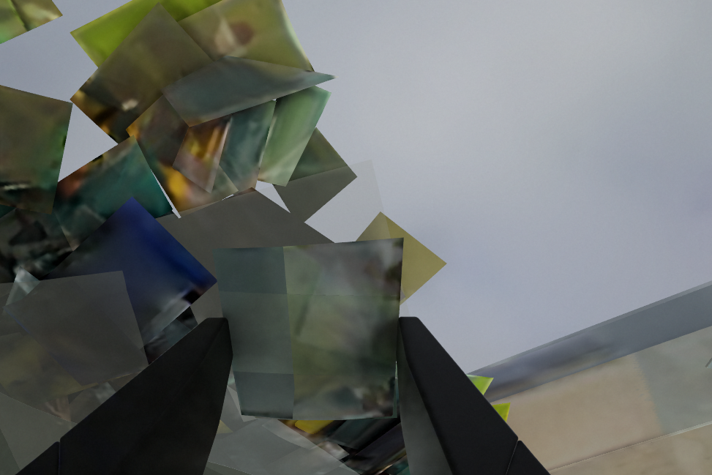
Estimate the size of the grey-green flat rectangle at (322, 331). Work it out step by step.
Physical size: about 3.5 cm
Endpoints: (230, 337), (397, 327)
Size in the image = sqrt((397 - 230)^2 + (337 - 327)^2) = 167 px
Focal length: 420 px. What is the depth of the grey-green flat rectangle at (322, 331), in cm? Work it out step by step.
Depth = focal length * physical size / size in the image = 420 * 3.5 / 167 = 8.8 cm
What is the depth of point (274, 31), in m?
0.116
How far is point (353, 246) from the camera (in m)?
0.080
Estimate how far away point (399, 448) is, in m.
0.174
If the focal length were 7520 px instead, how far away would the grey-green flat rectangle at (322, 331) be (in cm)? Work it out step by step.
Depth = focal length * physical size / size in the image = 7520 * 3.5 / 167 = 157.6 cm
